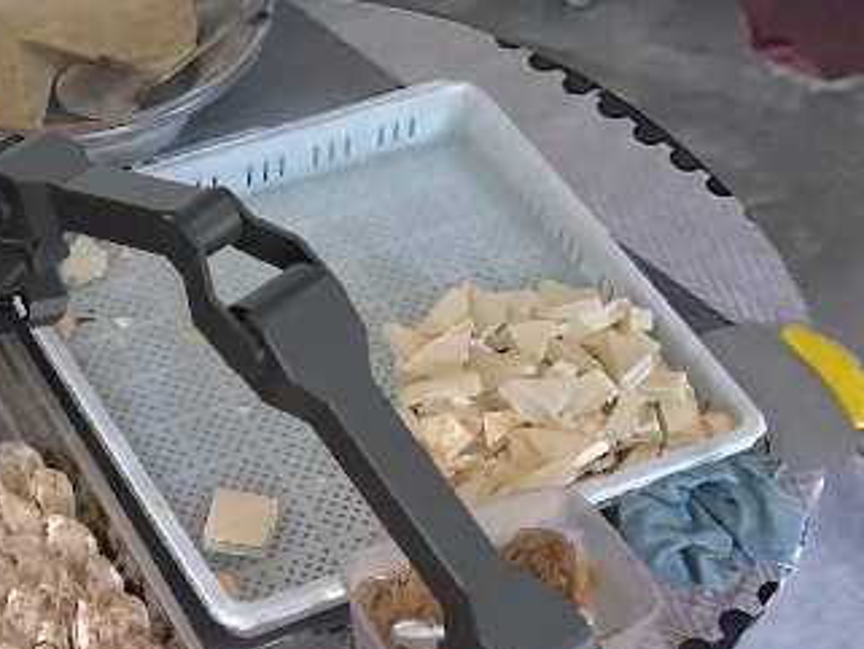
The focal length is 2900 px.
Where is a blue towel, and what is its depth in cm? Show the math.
Pixel: (736, 510)
Opposite edges: (690, 468), (733, 586)
Size in the image = √((733 − 690)² + (586 − 468)²) = 126 px
Physical size ≈ 9.5 cm
Depth = focal length × physical size ÷ size in the image = 2900 × 9.5 ÷ 126 = 218.7 cm
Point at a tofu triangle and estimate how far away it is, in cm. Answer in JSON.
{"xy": [437, 356], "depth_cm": 224.4}
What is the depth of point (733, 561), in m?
2.178
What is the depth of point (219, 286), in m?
2.367
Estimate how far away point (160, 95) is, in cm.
253.8
